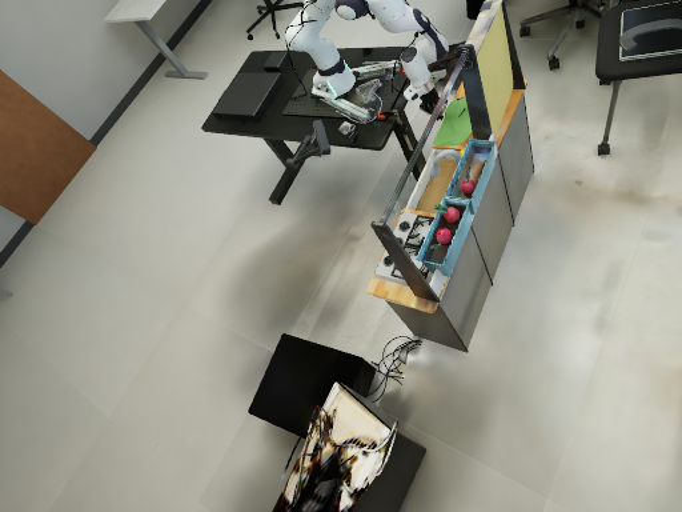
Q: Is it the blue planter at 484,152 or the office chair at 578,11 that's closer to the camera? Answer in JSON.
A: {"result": "blue planter"}
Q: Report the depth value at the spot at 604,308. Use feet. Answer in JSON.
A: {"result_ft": 6.4}
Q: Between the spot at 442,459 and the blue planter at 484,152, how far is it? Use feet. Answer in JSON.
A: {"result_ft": 4.1}
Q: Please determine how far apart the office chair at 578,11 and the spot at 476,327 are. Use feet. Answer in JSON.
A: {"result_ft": 6.3}
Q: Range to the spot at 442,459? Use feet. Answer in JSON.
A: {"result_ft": 6.3}
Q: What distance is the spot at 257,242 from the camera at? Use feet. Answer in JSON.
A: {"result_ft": 9.8}
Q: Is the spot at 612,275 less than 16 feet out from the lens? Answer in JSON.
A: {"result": true}
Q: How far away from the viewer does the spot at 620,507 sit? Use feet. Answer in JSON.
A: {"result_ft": 5.3}
